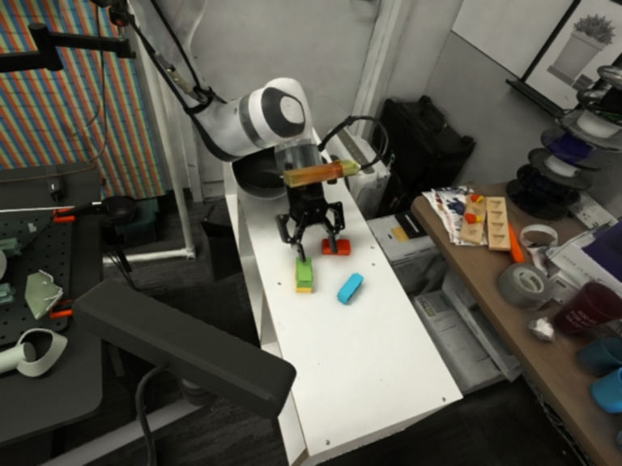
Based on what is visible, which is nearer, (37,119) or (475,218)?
(475,218)

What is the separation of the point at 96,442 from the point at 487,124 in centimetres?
169.1

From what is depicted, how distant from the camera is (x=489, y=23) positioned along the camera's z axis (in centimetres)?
139.8

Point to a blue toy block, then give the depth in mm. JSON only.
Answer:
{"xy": [351, 286], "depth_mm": 680}

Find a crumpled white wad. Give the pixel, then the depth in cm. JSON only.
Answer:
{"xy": [538, 328], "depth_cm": 78.1}

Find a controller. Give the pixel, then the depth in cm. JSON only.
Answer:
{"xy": [26, 353], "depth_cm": 51.3}

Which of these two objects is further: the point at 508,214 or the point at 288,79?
the point at 508,214

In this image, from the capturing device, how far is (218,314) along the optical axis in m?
1.519

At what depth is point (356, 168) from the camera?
60.6cm

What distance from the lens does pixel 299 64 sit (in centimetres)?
160.4

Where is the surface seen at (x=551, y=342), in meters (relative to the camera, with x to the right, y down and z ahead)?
(0.570, 0.261, 0.789)

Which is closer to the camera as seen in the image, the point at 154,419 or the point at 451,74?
the point at 154,419

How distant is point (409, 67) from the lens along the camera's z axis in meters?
1.678

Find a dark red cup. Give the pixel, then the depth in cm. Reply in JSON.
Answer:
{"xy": [577, 311], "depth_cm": 75.1}

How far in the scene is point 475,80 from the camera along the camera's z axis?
151.4 cm

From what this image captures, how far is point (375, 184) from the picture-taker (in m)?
1.578

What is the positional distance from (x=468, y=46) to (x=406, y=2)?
35.3cm

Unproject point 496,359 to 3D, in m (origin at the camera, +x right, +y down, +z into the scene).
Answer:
(0.686, 0.467, 1.224)

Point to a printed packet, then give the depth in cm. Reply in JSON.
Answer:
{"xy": [448, 199], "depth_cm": 106.9}

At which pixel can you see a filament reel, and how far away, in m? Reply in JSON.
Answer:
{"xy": [523, 195], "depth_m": 1.139}

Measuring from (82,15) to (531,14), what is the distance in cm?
156.5

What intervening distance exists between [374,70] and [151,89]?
1.125 m

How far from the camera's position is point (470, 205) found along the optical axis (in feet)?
3.438
